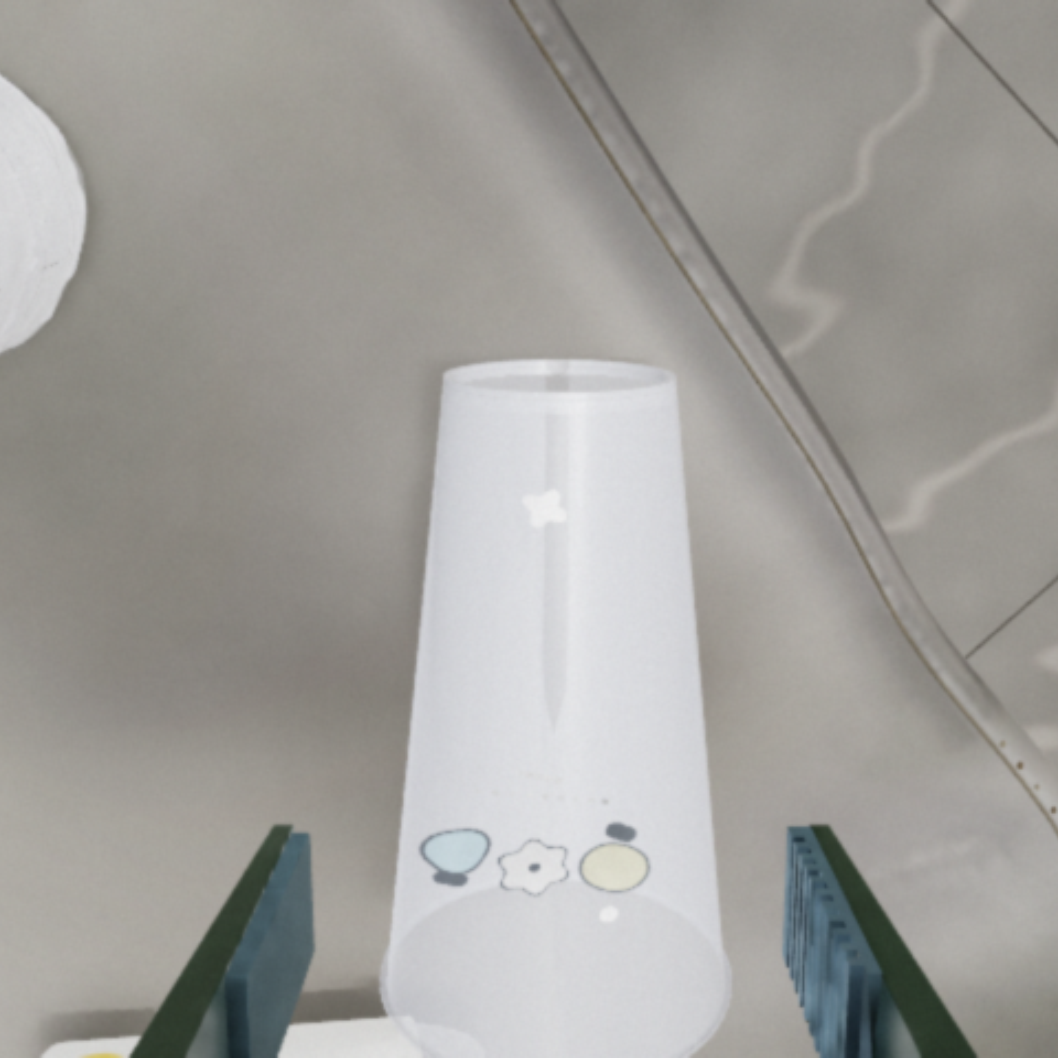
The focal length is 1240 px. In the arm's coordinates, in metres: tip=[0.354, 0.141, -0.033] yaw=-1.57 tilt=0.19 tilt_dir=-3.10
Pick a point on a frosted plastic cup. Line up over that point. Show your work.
Frosted plastic cup: pixel (514, 915)
Where the gripper would land: (549, 768)
Gap right in the image ≈ -0.008 m
Gap up in the image ≈ -0.031 m
Image right, in the arm's axes = (cos(yaw), sin(yaw)) = (cos(-1.57), sin(-1.57)) = (0.001, -1.000)
Image up, in the arm's axes = (-sin(yaw), cos(yaw)) = (1.000, 0.001)
Move = gap right · image right + gap up · image up = -0.008 · (0.001, -1.000) + (-0.031) · (1.000, 0.001) = (-0.031, 0.008) m
Target = tip + move = (0.354, 0.141) + (-0.031, 0.008) = (0.323, 0.149) m
Distance to move = √((-0.031)² + 0.008²) = 0.032 m
Lined up to begin with (within 0.02 m)? 0.032 ≥ 0.02, so no
